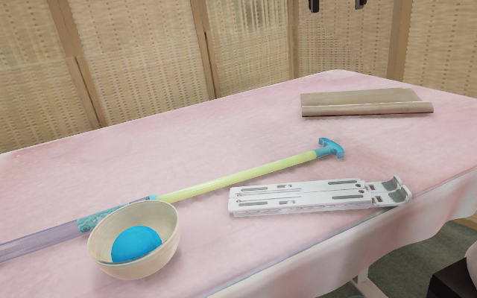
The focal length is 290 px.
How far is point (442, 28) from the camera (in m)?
1.06
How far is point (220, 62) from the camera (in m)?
1.29
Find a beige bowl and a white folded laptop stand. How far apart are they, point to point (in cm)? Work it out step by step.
Beige bowl: at (169, 229), depth ~ 42.7 cm
White folded laptop stand: at (332, 200), depth ~ 44.5 cm
Gap in the image plane ~ 24.4 cm
Depth gap = 44.5 - 42.7 = 1.8 cm
Total distance = sqrt(gap in the image plane**2 + depth gap**2) = sqrt(24.4**2 + 1.8**2) = 24.5 cm
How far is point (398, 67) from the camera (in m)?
1.22
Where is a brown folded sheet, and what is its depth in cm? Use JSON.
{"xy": [326, 106], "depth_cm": 75.8}
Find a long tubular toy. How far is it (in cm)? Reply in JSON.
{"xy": [54, 236], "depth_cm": 44.1}
